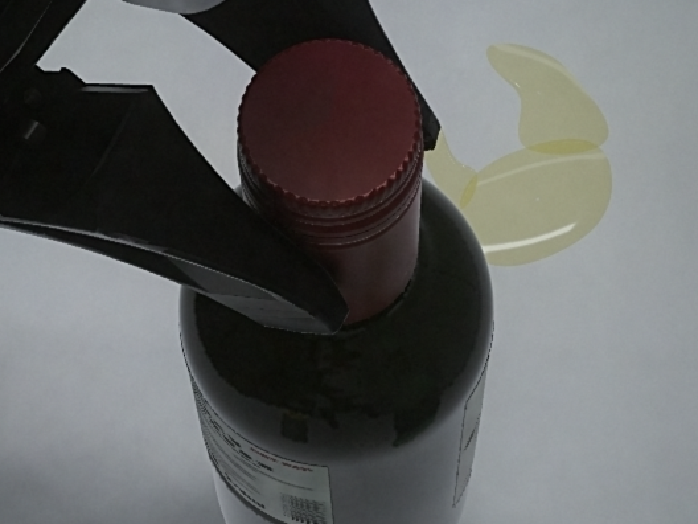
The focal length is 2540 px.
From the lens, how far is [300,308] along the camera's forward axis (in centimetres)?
42.1

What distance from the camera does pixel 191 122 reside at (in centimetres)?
70.7

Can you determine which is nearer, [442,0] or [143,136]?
[143,136]

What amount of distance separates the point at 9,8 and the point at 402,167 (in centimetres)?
7.9

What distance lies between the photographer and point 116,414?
0.679 metres

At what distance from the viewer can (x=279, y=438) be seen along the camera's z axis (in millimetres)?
476

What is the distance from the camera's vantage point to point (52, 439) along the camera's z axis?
26.66 inches

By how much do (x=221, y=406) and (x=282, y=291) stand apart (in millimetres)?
71

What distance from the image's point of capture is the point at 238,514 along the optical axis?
565mm

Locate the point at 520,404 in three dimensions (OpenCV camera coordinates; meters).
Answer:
(0.046, 0.038, 0.681)

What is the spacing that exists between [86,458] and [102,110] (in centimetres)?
30.8

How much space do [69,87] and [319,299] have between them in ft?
0.199

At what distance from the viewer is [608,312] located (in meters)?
0.689

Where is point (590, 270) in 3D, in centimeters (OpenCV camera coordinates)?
(6.6, 0.2, 69.3)

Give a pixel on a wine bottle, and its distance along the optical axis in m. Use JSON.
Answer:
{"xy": [348, 523], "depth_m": 0.529}

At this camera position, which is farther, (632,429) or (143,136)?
(632,429)

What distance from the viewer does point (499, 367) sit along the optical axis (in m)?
0.684
